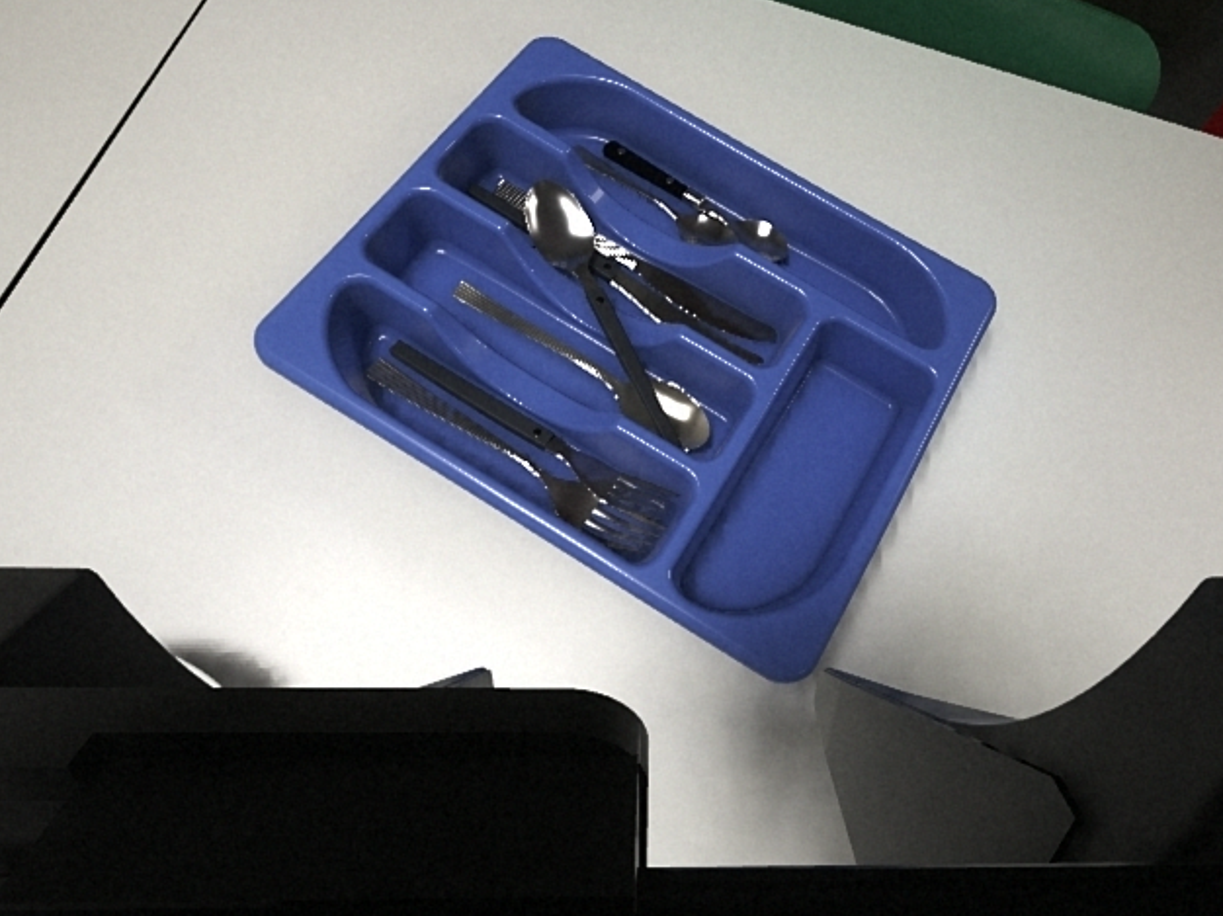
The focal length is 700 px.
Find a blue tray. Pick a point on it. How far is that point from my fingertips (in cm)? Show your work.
Where the fingertips would meet: at (656, 683), depth ≈ 15.9 cm
Blue tray: at (841, 459), depth ≈ 43.9 cm
Ahead = object depth - fingertip depth = 43.9 - 15.9 = 28.0 cm
Right of the fingertips ≈ 10.4 cm
Down from the fingertips ≈ -5.4 cm
Distance = sqrt(ahead^2 + right^2 + down^2) = sqrt(28.0^2 + 10.4^2 + (-5.4)^2) = 30.4 cm
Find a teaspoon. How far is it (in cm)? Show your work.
Location: (749, 235)
Edge pixels: (605, 144), (787, 253)
Size in pixels = sqrt((787 - 605)^2 + (253 - 144)^2) = 212 px
Actual size ≈ 14.6 cm
Distance from the camera = focal length * actual size / size in pixels = 700 * 14.6 / 212 = 48.2 cm
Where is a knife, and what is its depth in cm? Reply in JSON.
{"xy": [755, 329], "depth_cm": 45.5}
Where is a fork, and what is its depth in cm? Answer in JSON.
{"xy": [579, 499], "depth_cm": 40.8}
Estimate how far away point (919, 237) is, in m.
0.501
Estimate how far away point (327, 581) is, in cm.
38.3
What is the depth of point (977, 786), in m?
0.086
